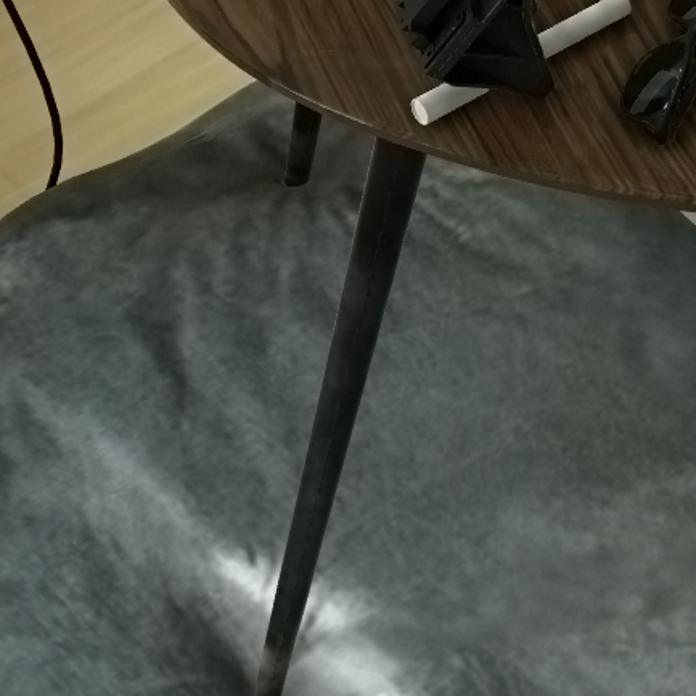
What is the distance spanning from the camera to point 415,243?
3.757 meters

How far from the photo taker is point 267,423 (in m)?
3.610

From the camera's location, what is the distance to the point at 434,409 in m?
3.640

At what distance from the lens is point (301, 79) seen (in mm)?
3174

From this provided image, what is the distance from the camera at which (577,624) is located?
3.517m

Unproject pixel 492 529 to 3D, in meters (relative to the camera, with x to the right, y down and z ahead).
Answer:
(0.091, 0.115, 3.566)

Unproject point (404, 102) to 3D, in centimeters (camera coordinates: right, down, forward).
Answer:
(3.2, -13.8, 315.9)

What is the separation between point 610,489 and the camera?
3594mm

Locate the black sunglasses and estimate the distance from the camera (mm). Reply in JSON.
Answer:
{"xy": [659, 65], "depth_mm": 3148}

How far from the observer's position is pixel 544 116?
10.330ft

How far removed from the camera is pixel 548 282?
3.728 m
